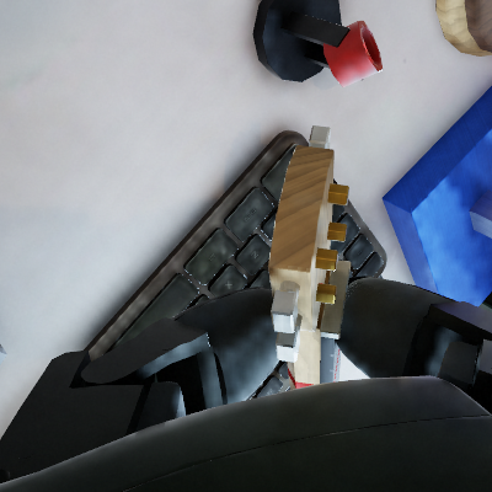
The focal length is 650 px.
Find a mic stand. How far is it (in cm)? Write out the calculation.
Position in the image: (288, 39)
Opposite edges: (254, 43), (376, 43)
Apparent size = 376 − 254 = 122 px
Actual size ≈ 5.1 cm
Distance from the camera = focal length × actual size / apparent size = 650 × 5.1 / 122 = 27.2 cm
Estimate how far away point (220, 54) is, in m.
0.269
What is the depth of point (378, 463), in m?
0.067
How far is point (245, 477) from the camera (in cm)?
6.3
